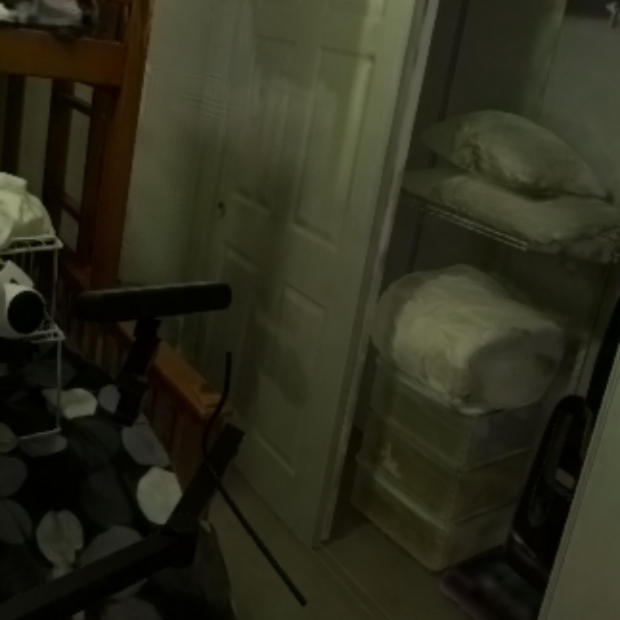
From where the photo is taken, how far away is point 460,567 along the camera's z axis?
99.03 inches

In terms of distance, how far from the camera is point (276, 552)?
252.9 centimetres

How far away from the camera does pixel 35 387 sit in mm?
1538

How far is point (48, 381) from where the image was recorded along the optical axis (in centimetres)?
157.5

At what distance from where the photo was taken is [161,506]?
141.7 centimetres

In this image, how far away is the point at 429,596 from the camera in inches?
98.09

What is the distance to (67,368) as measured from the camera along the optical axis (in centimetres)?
162.6

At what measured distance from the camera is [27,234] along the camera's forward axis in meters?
1.352
